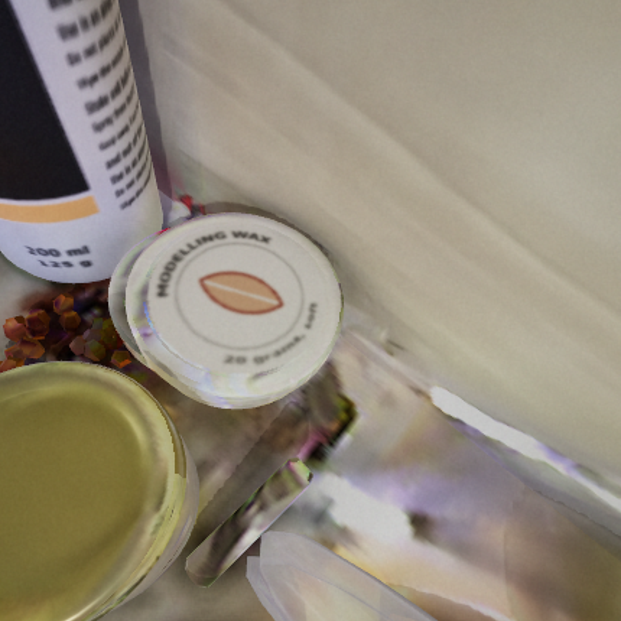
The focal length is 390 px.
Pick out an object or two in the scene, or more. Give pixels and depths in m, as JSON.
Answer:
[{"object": "round tin", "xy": [226, 288], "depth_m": 0.095}]

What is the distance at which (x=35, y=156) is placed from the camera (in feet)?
0.295

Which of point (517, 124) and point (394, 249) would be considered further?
point (394, 249)

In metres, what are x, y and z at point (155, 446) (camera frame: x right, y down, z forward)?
(-0.027, 0.024, 0.066)

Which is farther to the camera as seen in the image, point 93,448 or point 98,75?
point 98,75

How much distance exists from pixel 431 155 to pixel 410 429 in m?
0.085

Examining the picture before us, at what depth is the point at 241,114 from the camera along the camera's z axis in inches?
3.98

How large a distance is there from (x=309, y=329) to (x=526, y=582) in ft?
0.321

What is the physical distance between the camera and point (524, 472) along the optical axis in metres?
0.117

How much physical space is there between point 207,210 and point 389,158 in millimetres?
82

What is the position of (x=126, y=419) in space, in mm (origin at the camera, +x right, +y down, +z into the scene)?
(-33, 20, 69)

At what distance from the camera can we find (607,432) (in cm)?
8.7

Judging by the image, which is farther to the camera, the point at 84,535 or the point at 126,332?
the point at 126,332

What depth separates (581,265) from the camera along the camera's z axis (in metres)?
0.068

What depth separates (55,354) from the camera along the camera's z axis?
0.387ft

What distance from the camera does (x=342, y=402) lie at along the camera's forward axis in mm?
125

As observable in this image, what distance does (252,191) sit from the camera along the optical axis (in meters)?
0.118
